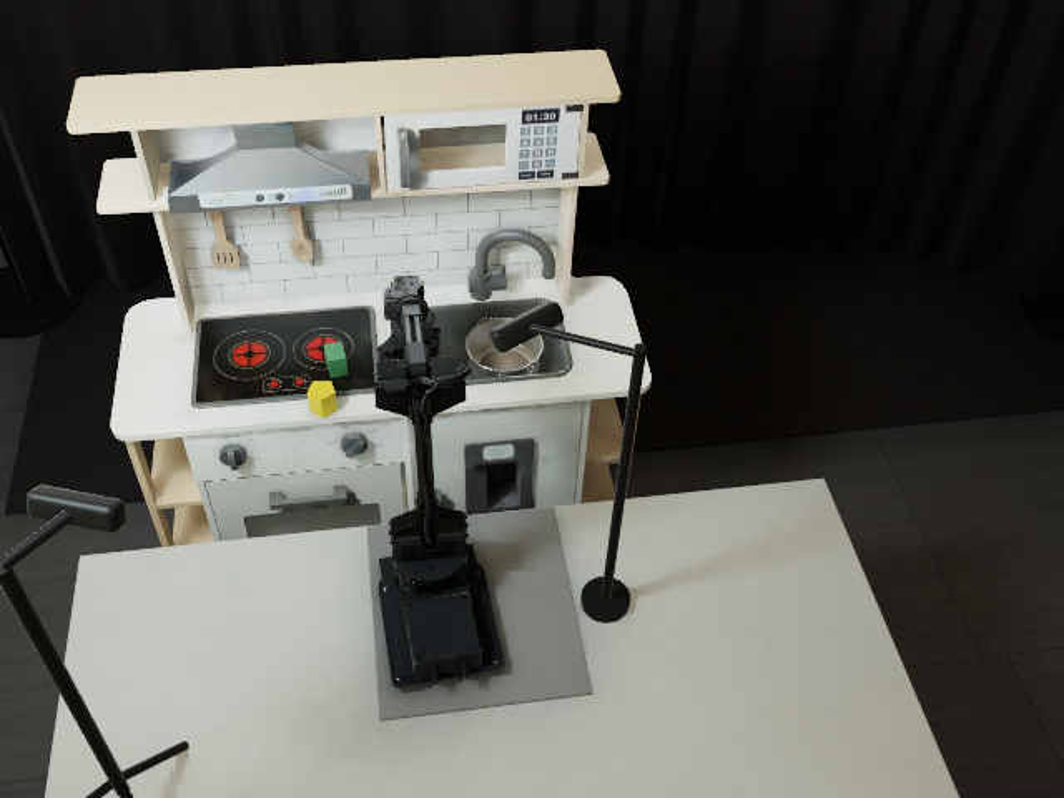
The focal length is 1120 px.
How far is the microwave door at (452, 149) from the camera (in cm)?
155.5
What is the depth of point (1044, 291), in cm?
268.5
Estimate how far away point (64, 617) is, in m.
2.037
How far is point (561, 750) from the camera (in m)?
1.431
